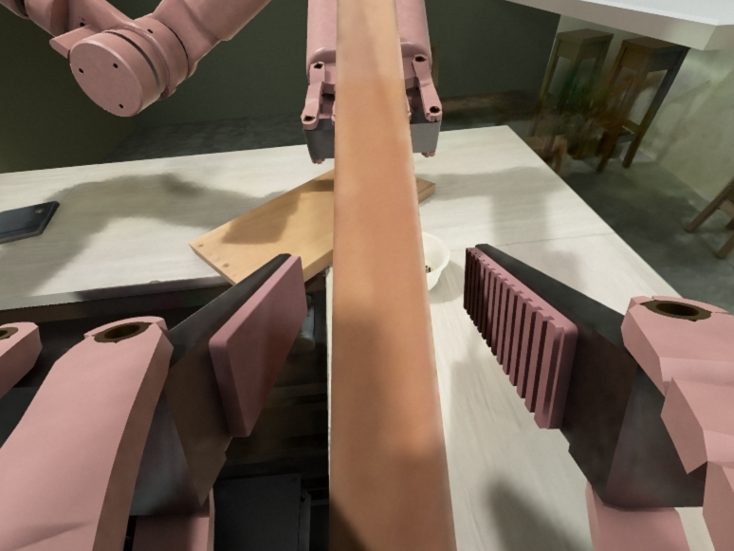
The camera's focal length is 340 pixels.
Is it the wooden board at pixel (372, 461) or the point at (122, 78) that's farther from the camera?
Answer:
Of the wooden board at pixel (372, 461) and the point at (122, 78), the more remote from the camera is the point at (122, 78).
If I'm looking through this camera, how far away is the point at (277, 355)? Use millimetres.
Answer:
In camera coordinates, the point at (277, 355) has a depth of 77 millimetres.
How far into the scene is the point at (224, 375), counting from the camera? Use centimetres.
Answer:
Seen from the camera, the point at (224, 375) lies at a depth of 5.4 centimetres.
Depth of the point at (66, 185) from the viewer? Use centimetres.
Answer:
In this image, the depth of the point at (66, 185) is roughly 73.8 centimetres.
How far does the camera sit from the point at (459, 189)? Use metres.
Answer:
Looking through the camera, the point at (459, 189) is about 0.622 metres away.
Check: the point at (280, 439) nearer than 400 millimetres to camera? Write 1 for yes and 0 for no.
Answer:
0
